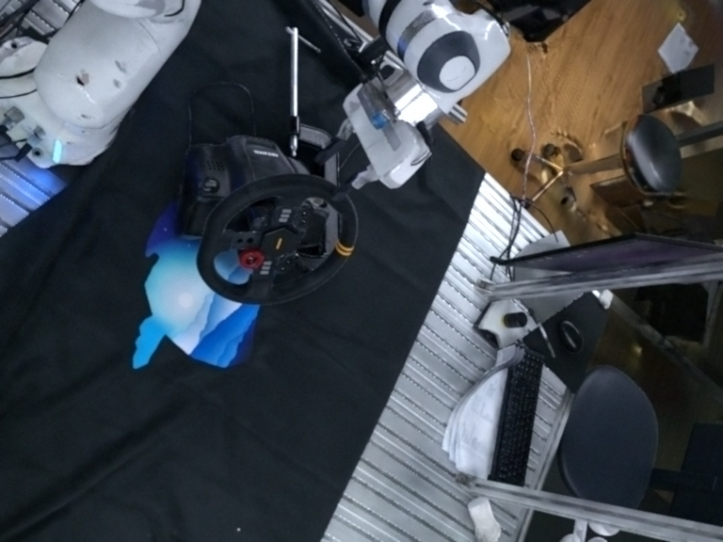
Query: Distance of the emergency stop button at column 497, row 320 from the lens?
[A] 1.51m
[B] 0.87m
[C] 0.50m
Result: [A]
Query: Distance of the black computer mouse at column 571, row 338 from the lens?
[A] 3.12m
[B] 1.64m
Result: [B]
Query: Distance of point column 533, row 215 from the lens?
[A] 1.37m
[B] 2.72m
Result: [B]
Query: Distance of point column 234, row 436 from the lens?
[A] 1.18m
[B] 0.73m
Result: [A]
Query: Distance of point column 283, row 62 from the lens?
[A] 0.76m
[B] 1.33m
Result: [B]
